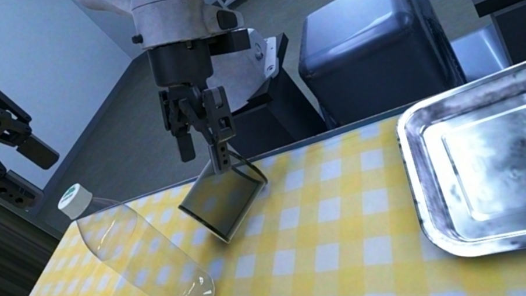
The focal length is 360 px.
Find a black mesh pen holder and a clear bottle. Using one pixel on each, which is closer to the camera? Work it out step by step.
Black mesh pen holder: pixel (209, 207), depth ≈ 44.5 cm
Clear bottle: pixel (181, 285), depth ≈ 40.2 cm
Compare the depths: 40.2 < 44.5
Closer: clear bottle
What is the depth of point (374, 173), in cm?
40.7
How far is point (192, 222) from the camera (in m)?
0.567
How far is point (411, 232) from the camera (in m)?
0.336
